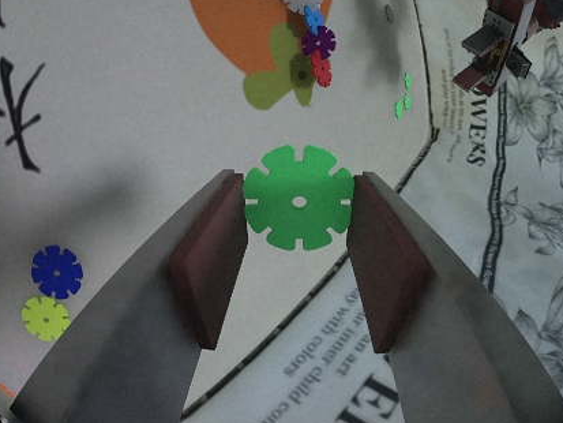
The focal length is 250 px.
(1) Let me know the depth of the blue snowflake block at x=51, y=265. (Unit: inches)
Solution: 3.7
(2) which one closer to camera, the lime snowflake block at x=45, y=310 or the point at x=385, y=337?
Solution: point at x=385, y=337
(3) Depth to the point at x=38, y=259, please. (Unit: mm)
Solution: 88
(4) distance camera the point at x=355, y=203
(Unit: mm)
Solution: 66
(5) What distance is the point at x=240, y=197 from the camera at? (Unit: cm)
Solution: 6.7
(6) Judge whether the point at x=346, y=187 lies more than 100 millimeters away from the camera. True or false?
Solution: False
